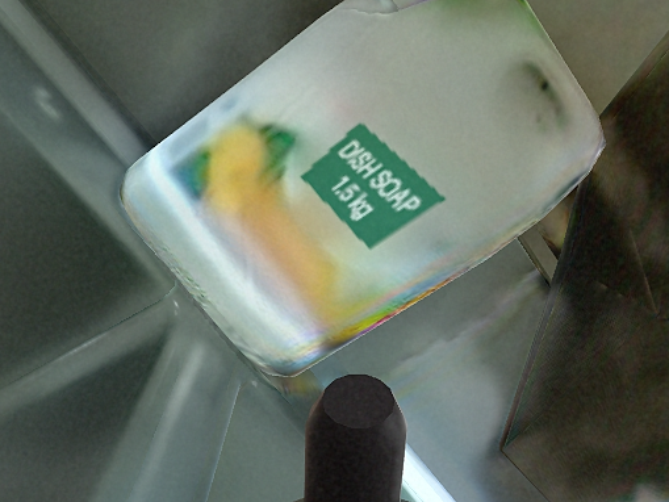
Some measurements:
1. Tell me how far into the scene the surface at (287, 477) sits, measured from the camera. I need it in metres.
0.493
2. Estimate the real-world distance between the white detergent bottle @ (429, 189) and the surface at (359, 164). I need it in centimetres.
3.7
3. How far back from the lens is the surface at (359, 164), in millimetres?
395
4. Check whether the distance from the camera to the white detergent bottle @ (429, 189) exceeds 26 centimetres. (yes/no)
yes
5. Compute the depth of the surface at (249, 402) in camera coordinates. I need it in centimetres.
46.7
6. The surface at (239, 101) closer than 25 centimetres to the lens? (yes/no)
no
